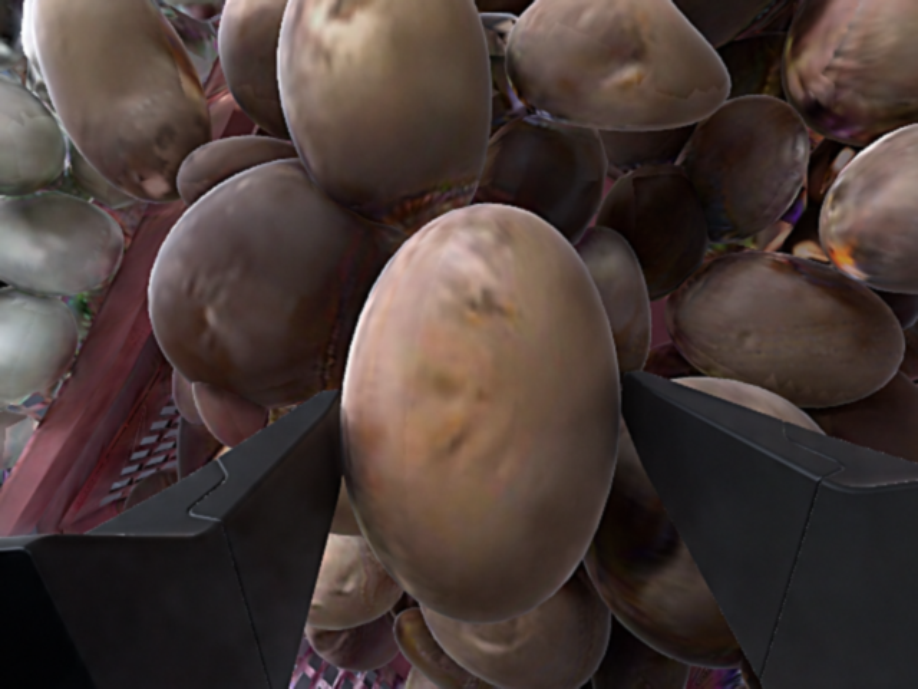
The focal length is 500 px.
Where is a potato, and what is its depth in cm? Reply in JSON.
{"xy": [532, 416], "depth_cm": 8.9}
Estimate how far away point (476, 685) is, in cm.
19.4
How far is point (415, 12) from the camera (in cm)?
11.9
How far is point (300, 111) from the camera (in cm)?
12.5
